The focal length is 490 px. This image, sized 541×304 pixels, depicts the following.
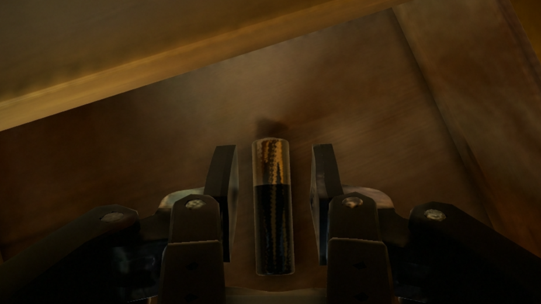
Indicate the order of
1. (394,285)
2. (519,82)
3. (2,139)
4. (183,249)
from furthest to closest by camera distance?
(2,139), (519,82), (394,285), (183,249)

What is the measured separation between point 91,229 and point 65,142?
0.085 metres

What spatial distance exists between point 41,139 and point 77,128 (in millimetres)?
13

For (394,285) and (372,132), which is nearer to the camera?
(394,285)

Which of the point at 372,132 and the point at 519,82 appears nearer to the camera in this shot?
the point at 519,82

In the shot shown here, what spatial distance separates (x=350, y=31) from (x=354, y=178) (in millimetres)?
63

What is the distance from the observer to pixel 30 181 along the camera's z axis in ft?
0.596

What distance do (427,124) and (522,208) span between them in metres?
0.049

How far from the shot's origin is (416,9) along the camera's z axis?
19.6 cm

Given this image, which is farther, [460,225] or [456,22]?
[456,22]

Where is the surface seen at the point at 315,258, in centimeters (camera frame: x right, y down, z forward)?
(1.7, 4.1, 18.8)

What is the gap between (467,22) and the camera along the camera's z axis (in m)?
0.169

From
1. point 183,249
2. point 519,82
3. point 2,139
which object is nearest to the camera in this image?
point 183,249

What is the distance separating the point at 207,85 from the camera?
0.197 meters

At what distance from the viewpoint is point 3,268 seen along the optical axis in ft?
0.325

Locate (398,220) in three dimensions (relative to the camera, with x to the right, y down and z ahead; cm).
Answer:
(3.3, 1.8, 12.5)

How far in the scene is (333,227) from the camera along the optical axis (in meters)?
0.112

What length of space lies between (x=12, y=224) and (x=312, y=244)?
4.33 inches

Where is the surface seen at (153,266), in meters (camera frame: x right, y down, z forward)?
(-0.028, 0.028, 0.119)

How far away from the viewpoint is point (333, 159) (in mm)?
150

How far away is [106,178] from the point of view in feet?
0.607

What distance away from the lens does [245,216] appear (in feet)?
0.617

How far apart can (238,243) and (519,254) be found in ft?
0.349
